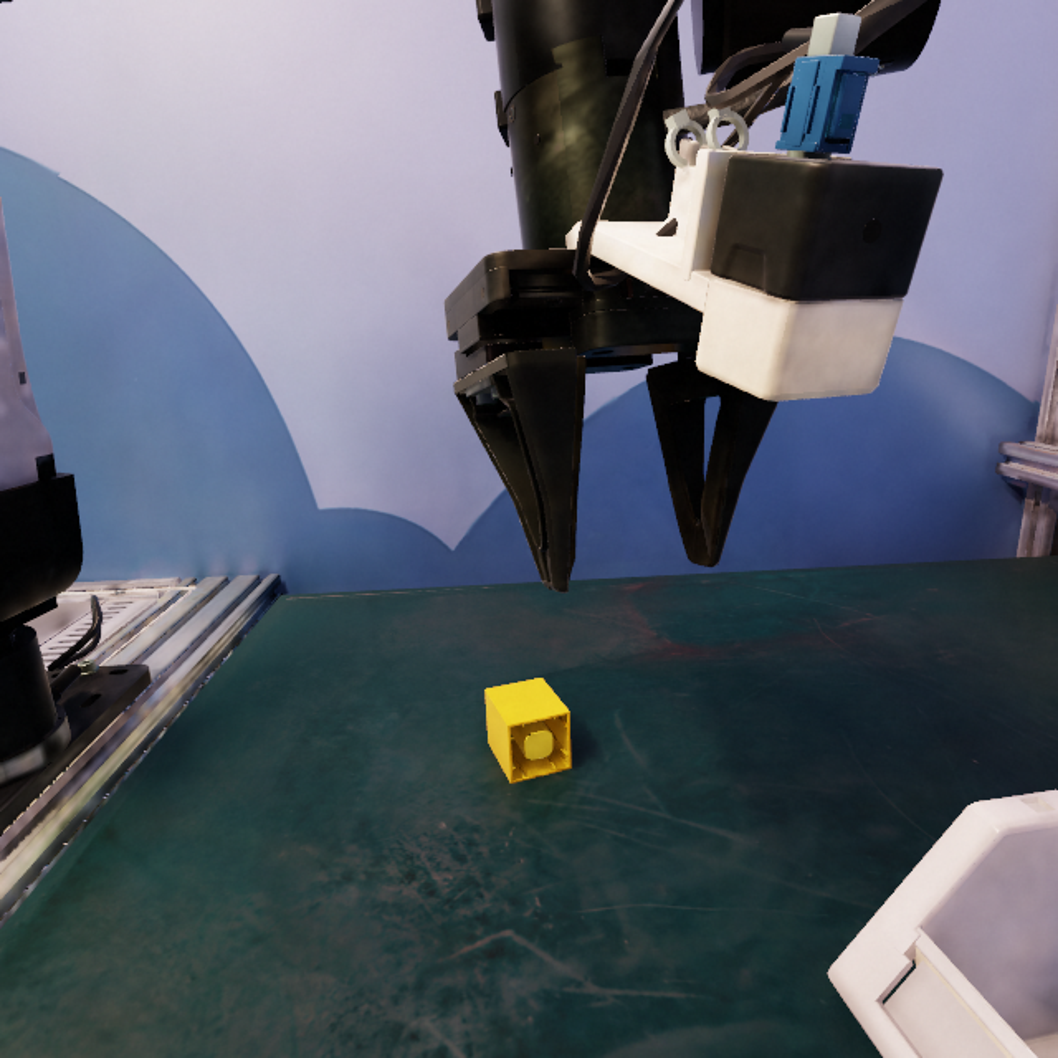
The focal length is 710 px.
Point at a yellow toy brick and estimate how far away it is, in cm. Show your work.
Position in the image: (519, 743)
Opposite edges: (519, 682), (539, 776)
Span in pixels = √((539 − 519)² + (776 − 682)²) = 96 px
Actual span ≈ 4.8 cm
Depth = focal length × actual span / span in pixels = 710 × 4.8 / 96 = 35.5 cm
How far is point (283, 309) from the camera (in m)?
0.608
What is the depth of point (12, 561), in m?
0.309
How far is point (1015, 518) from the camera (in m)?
0.686
